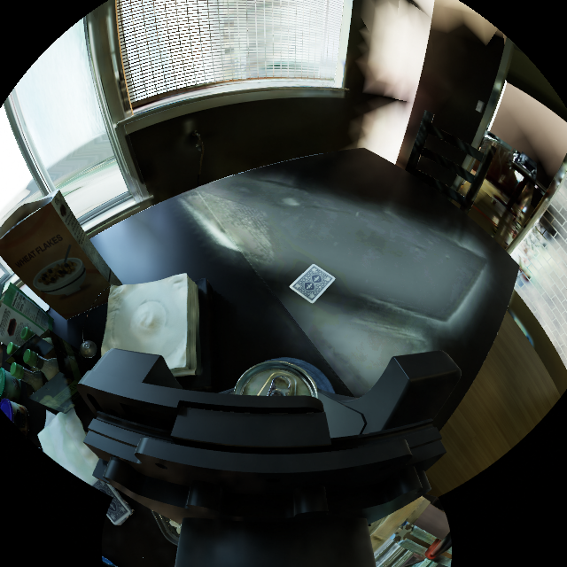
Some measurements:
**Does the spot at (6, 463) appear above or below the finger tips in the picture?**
below

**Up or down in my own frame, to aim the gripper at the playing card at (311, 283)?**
down

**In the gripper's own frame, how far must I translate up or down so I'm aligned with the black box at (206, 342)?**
4.1 inches down

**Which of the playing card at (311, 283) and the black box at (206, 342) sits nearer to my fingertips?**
closer: the black box

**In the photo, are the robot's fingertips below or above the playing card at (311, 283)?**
below

